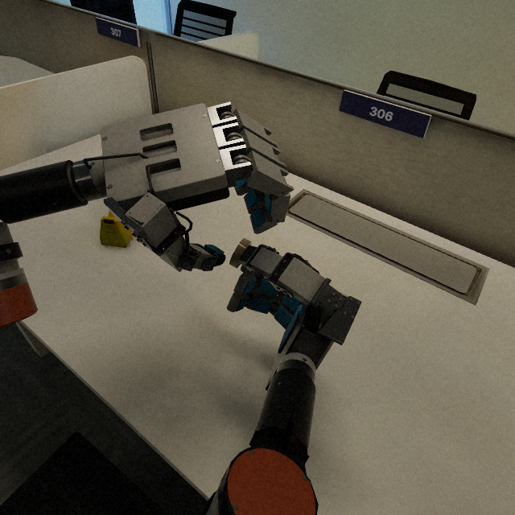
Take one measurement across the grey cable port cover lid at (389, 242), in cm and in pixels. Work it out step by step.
True span ≈ 45.1 cm
Edges: (299, 200), (471, 281)
Span in pixels = √((471 − 299)² + (281 − 200)²) = 190 px
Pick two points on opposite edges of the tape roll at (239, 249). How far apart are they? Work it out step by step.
True span ≈ 3.9 cm
Edges: (232, 266), (246, 239)
Span in pixels = √((246 − 232)² + (266 − 239)²) = 30 px
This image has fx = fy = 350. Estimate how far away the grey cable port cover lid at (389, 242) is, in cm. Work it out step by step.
Distance = focal length × true span ÷ span in pixels = 350 × 45.1 ÷ 190 = 83.1 cm
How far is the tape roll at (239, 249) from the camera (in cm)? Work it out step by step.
Distance = focal length × true span ÷ span in pixels = 350 × 3.9 ÷ 30 = 45.5 cm
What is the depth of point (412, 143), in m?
0.84
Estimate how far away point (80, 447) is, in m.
0.82
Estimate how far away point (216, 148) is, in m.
0.35
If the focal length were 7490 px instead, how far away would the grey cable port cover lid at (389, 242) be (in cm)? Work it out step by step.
Distance = focal length × true span ÷ span in pixels = 7490 × 45.1 ÷ 190 = 1777.9 cm
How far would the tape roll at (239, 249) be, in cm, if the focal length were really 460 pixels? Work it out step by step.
Distance = focal length × true span ÷ span in pixels = 460 × 3.9 ÷ 30 = 59.8 cm
